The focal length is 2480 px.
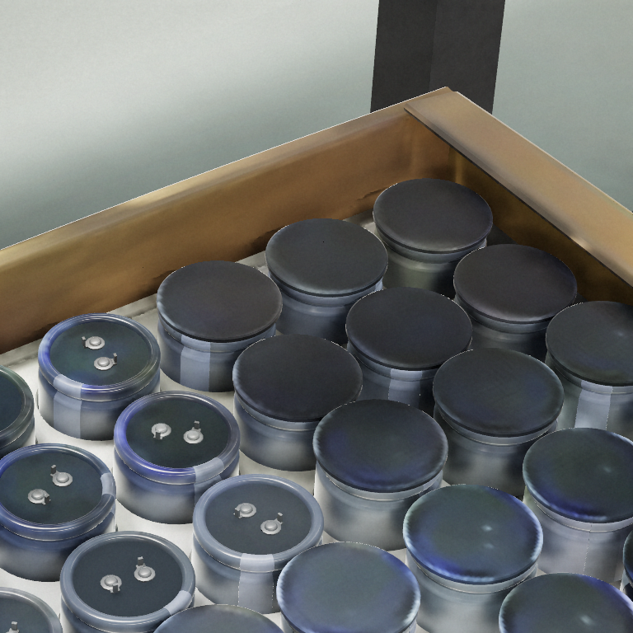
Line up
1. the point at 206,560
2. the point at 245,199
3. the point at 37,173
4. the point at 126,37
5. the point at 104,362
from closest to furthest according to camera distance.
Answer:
the point at 206,560, the point at 104,362, the point at 245,199, the point at 37,173, the point at 126,37

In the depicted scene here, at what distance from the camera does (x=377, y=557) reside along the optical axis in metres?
0.70

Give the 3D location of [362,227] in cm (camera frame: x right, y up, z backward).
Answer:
(1.6, 3.1, -86.4)

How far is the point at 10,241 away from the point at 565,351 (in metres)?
0.70

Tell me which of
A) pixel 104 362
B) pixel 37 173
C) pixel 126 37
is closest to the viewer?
pixel 104 362

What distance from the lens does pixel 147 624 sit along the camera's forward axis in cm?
68.5

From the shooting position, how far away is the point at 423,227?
82.9 centimetres

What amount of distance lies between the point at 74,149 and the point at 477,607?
2.691 ft

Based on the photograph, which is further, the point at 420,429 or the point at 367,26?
the point at 367,26

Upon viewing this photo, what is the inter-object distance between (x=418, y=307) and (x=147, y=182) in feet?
2.25

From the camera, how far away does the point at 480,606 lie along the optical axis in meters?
0.70

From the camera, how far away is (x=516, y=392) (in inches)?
29.84

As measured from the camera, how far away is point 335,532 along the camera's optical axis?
0.74m

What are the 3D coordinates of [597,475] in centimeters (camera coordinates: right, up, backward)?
(8.3, -4.7, -73.1)

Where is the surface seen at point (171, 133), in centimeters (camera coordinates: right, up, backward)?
(-8.8, 11.0, -149.8)

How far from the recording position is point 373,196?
2.853 feet

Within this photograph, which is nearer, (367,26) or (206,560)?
(206,560)

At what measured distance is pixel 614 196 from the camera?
4.882ft

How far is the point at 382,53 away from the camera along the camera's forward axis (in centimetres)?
118.8

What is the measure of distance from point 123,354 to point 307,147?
108 millimetres

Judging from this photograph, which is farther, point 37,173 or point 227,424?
point 37,173

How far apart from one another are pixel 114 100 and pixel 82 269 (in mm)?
727

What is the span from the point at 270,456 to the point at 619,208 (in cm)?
14.6
